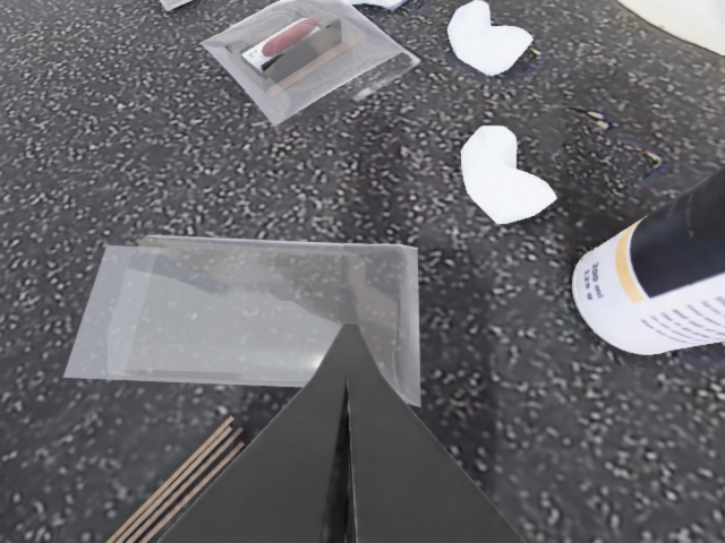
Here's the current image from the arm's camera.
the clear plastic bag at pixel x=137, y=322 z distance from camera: 0.131 meters.
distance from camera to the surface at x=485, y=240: 0.175 meters.
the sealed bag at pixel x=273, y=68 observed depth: 0.192 meters.
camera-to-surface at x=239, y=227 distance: 0.175 meters.
